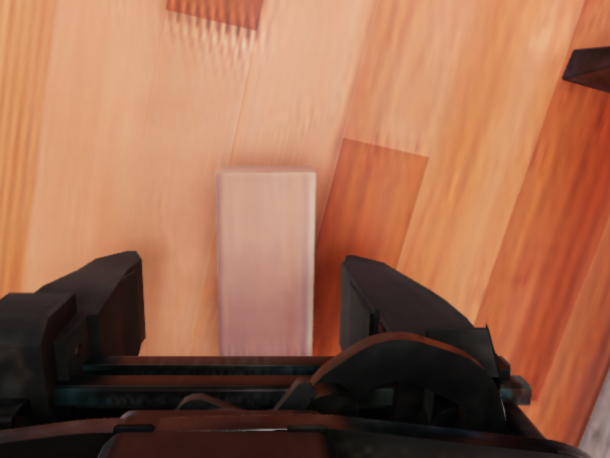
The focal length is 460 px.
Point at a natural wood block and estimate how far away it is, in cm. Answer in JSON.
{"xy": [254, 266], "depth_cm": 13.7}
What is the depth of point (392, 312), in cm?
8.5
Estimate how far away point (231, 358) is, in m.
0.085
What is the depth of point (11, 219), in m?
0.152
